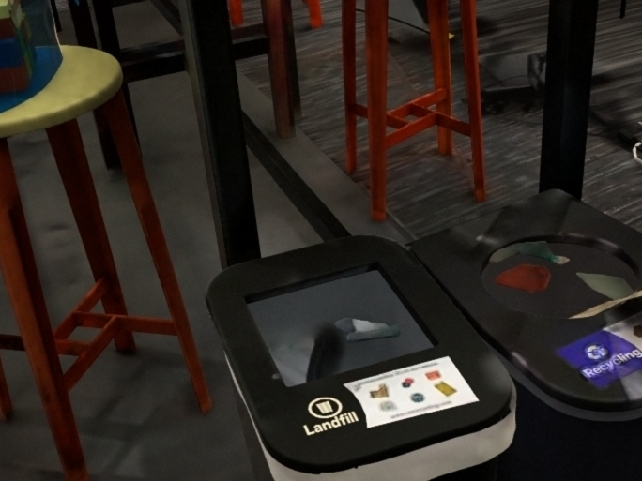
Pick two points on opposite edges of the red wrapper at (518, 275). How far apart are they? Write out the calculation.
Actual size ≈ 6.2 cm
Endpoints: (501, 273), (549, 281)
Apparent size = sqrt((549 - 501)^2 + (281 - 273)^2) = 49 px
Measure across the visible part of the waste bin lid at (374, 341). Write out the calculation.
Actual size ≈ 28.1 cm
Endpoints: (238, 384), (462, 315)
Apparent size = sqrt((462 - 238)^2 + (384 - 315)^2) = 234 px
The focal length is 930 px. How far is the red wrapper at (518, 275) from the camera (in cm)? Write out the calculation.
Distance = focal length * actual size / apparent size = 930 * 6.2 / 49 = 117.7 cm
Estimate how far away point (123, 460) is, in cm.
170.1
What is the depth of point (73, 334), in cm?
205.2
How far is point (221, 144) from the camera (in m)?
1.158
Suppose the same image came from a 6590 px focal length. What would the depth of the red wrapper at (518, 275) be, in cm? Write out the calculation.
Distance = focal length * actual size / apparent size = 6590 * 6.2 / 49 = 833.8 cm
